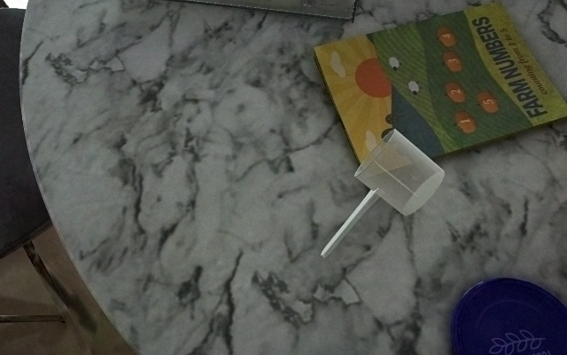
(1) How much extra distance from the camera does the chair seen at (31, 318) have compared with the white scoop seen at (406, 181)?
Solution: Around 60.6 cm, I think.
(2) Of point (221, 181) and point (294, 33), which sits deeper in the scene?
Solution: Point (294, 33), it's more distant.
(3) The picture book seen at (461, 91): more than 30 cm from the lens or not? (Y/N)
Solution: Y
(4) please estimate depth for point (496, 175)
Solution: About 34.0 cm.
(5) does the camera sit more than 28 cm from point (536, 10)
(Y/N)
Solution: Y
